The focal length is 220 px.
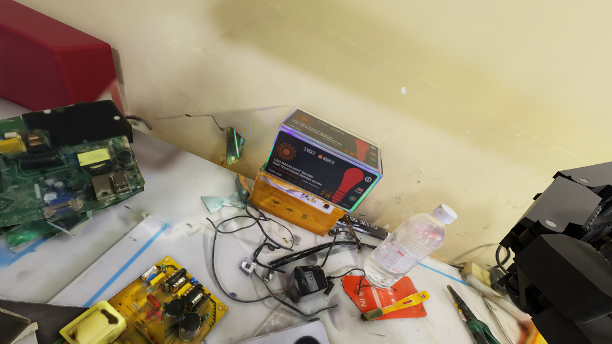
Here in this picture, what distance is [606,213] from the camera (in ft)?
0.44

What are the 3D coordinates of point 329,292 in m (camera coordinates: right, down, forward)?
(0.040, 0.205, 0.372)

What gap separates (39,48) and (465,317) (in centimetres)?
88.5

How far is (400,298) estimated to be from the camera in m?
0.42

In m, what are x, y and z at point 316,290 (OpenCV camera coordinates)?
(0.016, 0.186, 0.343)

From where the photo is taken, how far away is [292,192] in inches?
15.89

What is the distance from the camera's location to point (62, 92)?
39.4cm

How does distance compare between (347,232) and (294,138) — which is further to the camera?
(347,232)

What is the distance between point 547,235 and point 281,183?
334mm

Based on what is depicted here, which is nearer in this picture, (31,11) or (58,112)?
(58,112)

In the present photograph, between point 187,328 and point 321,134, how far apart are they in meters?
0.32

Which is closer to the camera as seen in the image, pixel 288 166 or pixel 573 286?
pixel 573 286

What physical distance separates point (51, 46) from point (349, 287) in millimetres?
638

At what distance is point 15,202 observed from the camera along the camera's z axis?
0.24 meters

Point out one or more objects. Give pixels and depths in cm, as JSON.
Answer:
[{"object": "green circuit board", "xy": [72, 165], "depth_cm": 27.3}, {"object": "clear plastic water bottle", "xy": [430, 232], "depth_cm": 34.5}, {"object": "orange-brown package", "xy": [315, 200], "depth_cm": 40.6}]

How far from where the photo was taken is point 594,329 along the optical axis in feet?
0.32

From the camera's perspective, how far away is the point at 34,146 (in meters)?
0.27

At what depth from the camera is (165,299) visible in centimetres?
29.1
